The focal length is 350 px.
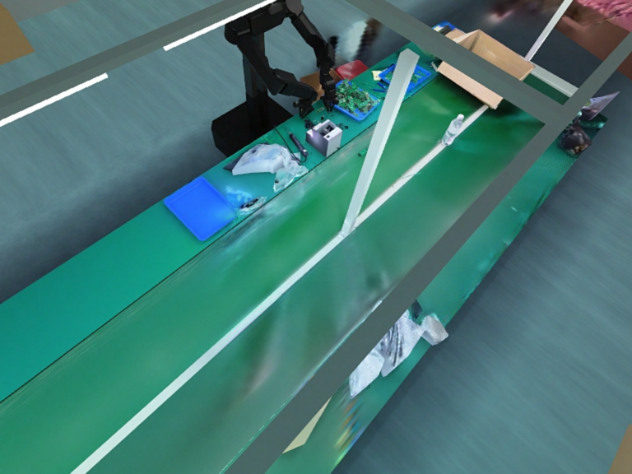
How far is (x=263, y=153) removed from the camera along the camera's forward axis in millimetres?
1999

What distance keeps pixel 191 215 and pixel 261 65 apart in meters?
0.891

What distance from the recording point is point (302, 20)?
83.45 inches

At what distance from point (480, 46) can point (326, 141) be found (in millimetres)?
1626

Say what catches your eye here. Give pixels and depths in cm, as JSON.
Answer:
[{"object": "plastic bag", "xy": [261, 154], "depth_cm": 200.0}, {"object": "boxy machine", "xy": [322, 140], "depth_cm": 206.7}, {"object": "blue tray", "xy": [202, 223], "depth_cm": 187.3}, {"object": "clear water bottle", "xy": [447, 139], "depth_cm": 227.7}]

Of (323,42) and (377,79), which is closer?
(323,42)

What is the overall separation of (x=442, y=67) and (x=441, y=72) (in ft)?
0.090

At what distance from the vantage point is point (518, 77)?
2605 mm

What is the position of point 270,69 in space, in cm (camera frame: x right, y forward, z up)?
(-24.6, 188.5, 90.3)

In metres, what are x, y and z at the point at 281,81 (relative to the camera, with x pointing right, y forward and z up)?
(-0.184, 1.887, 0.842)

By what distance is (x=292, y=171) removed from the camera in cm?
199.2

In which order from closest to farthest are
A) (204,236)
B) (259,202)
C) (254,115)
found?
1. (204,236)
2. (259,202)
3. (254,115)

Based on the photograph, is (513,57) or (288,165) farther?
(513,57)

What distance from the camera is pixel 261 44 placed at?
224.1 cm

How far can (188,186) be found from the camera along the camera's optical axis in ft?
6.402

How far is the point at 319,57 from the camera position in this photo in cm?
224.8

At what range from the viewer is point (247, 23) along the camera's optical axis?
6.233 feet

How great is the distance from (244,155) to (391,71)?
135.8cm
